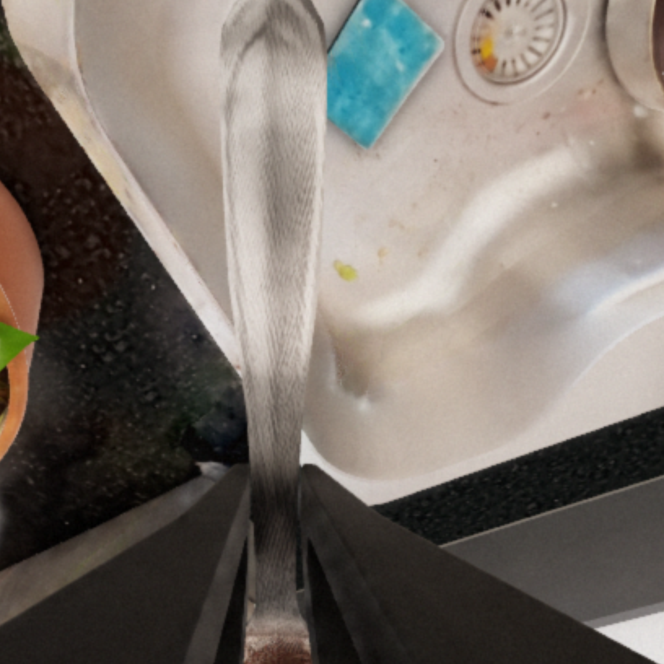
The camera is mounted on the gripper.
The lateral move that lines the hand up with the blue sponge @ (368, 57) is nine centimetres right.
Measured in the wrist cam image, the blue sponge @ (368, 57)'s vertical distance from the end effector's aim line is sixteen centimetres up.
From the look of it, the blue sponge @ (368, 57) is forty-one centimetres from the camera.
